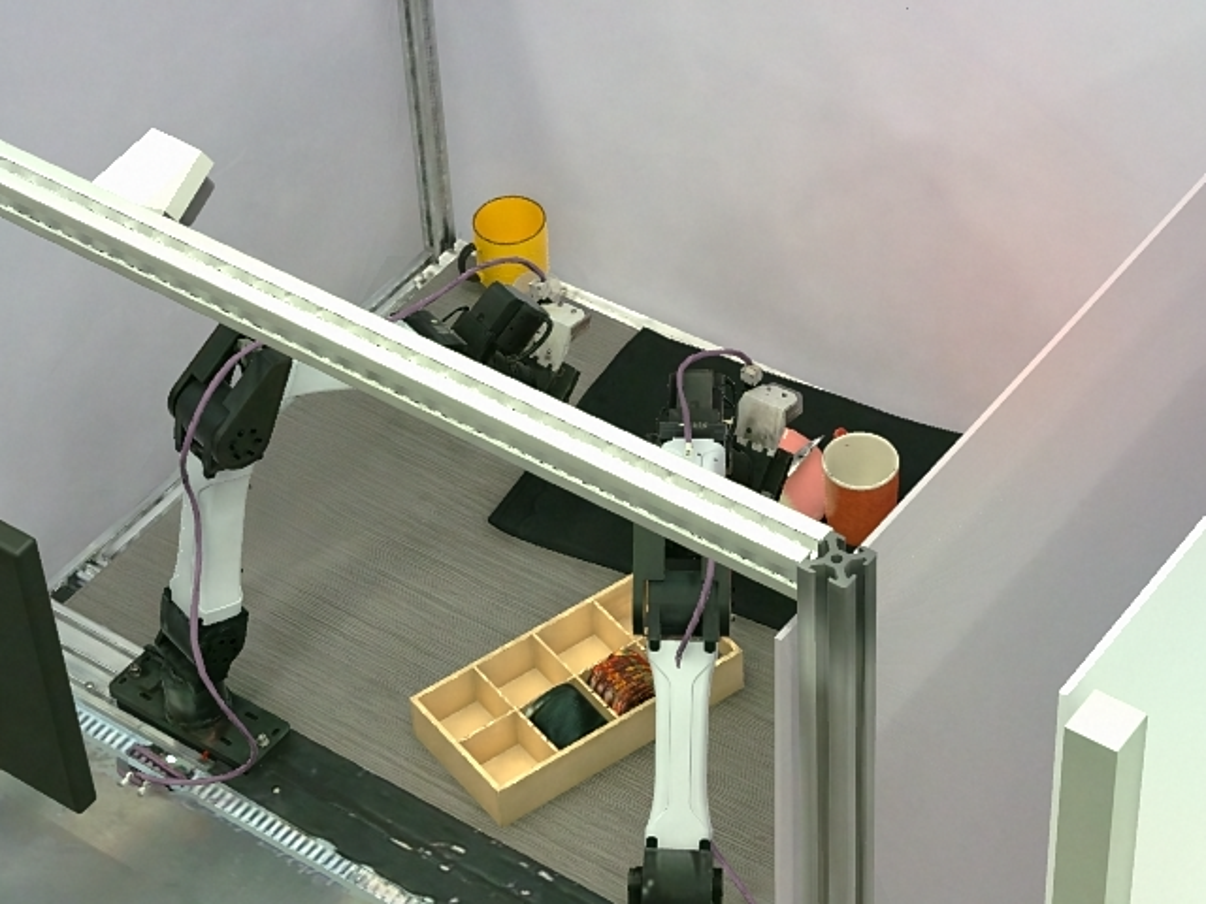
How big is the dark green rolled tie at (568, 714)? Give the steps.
True size ≈ 5.8 cm
Opposite edges: (546, 738), (585, 698)
Apparent size = sqrt((585 - 546)^2 + (738 - 698)^2) = 56 px
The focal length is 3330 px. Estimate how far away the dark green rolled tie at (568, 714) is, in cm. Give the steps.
Depth = focal length * true size / apparent size = 3330 * 5.8 / 56 = 344.9 cm
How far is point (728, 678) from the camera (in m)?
3.447
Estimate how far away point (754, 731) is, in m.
3.428
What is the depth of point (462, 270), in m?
3.906
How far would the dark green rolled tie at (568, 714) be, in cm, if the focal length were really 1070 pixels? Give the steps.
Depth = focal length * true size / apparent size = 1070 * 5.8 / 56 = 110.8 cm
